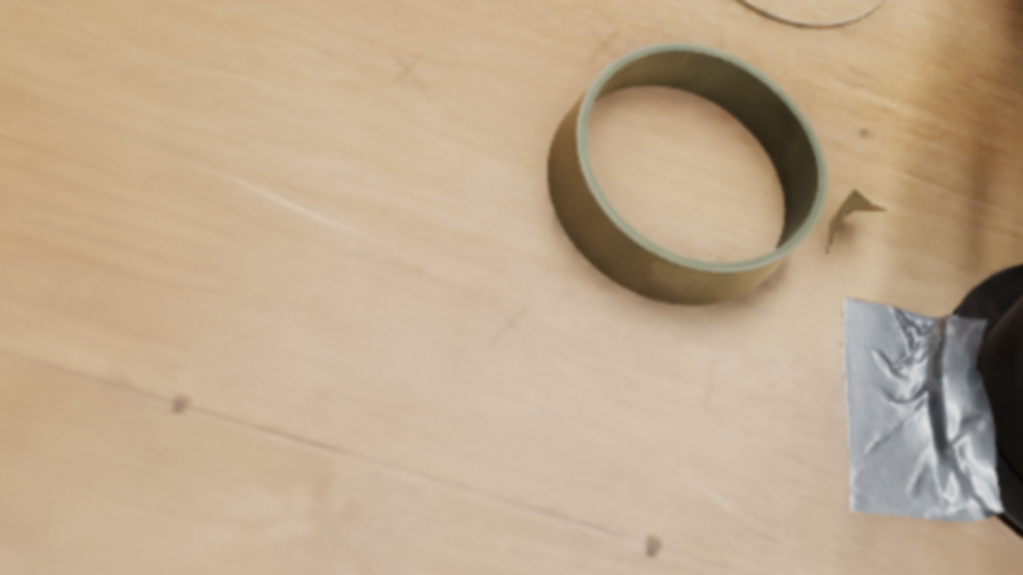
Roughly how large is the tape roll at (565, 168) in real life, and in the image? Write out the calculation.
True size ≈ 8.1 cm
Edges: (591, 81), (777, 267)
Size in the image = √((777 - 591)² + (267 - 81)²) = 263 px
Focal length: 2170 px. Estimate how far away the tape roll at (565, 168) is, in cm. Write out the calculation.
Distance from the camera = focal length × true size / size in the image = 2170 × 8.1 / 263 = 66.8 cm
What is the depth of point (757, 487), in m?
0.63
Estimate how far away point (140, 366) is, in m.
0.58
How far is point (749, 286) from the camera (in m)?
0.66
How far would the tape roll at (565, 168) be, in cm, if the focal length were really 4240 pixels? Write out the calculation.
Distance from the camera = focal length × true size / size in the image = 4240 × 8.1 / 263 = 130.6 cm
